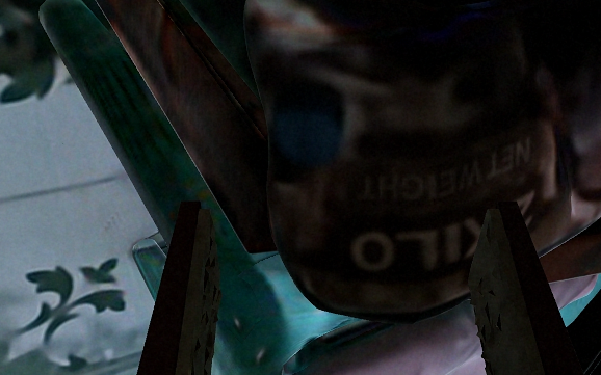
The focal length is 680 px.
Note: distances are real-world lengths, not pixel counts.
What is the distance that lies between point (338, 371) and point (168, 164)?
18.9 centimetres

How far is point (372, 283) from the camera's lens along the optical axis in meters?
0.171

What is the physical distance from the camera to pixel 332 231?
0.546 ft

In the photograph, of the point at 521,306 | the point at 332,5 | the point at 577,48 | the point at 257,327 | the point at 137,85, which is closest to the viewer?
the point at 521,306

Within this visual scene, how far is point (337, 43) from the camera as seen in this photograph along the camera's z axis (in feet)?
0.482

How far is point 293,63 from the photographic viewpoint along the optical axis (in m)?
0.149

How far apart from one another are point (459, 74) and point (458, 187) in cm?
2.7

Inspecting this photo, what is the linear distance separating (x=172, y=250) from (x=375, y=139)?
5.8 centimetres

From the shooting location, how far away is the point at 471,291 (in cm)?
13.9

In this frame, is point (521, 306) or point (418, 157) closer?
point (521, 306)

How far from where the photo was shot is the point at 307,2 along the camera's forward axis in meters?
0.147

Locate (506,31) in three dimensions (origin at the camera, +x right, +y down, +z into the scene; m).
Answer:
(0.047, -0.036, 0.156)

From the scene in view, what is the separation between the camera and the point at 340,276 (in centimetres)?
17.1

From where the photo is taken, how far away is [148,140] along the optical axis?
50.8 cm

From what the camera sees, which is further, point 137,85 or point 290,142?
point 137,85

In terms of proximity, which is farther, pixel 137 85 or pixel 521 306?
pixel 137 85

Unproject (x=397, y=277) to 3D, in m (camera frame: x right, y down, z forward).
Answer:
(0.024, 0.022, 0.169)

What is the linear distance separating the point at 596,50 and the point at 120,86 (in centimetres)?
43.6

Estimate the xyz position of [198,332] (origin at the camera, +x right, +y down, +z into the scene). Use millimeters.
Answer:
(-16, 23, 110)

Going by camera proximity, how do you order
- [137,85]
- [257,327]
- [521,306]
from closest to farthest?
[521,306]
[257,327]
[137,85]

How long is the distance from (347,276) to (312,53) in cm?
5.7

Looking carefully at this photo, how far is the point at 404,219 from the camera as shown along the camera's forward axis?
16.2 cm
